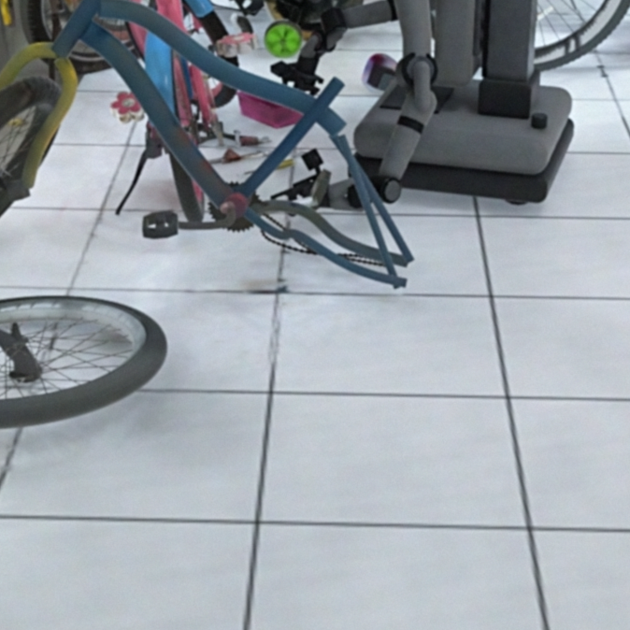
(1) Could you check which is nearer to the camera, pixel (233, 78) or pixel (260, 106)?
Solution: pixel (233, 78)
(2) Checking: how far is pixel (425, 126) from my camera right now in m?
Solution: 3.99
(3) Give the 3D distance separating pixel (410, 60) and pixel (128, 334). In m, please.
Solution: 1.01
